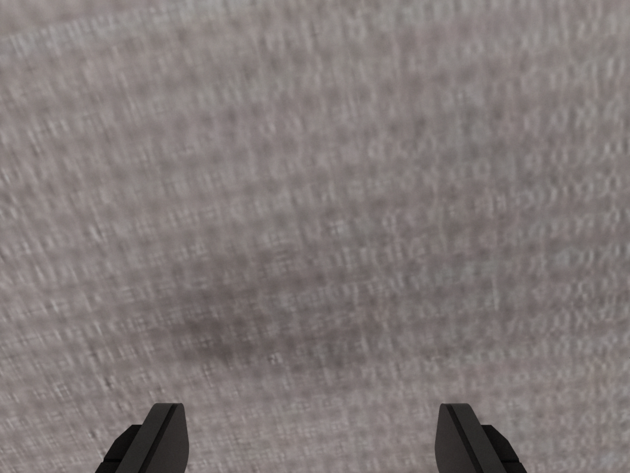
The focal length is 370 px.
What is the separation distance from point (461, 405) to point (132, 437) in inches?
3.40

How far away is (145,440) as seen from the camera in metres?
0.090

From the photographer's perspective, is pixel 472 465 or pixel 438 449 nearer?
pixel 472 465

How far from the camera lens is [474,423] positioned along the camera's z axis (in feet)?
0.310

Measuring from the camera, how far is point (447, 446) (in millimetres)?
99

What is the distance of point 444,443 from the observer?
101 mm

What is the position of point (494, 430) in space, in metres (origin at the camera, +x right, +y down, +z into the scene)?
(0.047, 0.051, 0.097)

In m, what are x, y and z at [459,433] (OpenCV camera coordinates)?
(0.036, 0.048, 0.092)

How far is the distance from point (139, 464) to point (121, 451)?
0.037 feet

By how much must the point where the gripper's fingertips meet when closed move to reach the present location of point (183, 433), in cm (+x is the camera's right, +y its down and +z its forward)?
(-3.6, 0.1, -0.4)

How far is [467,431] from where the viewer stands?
0.092 m

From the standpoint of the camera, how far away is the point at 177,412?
0.100 meters

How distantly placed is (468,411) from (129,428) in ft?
0.293

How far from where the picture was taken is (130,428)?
9.8 cm

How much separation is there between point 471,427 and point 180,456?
7.8cm

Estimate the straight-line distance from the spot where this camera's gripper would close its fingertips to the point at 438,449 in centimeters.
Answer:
3.7

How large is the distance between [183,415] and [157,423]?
1.2cm

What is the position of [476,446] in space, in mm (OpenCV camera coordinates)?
(38, 49, 88)

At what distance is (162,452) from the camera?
90 mm

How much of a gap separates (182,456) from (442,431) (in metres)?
0.073

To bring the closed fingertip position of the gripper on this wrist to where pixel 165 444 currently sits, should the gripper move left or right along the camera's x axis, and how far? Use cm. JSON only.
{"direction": "left", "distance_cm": 3.6}

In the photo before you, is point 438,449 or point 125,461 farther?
point 438,449

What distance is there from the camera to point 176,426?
0.100 metres
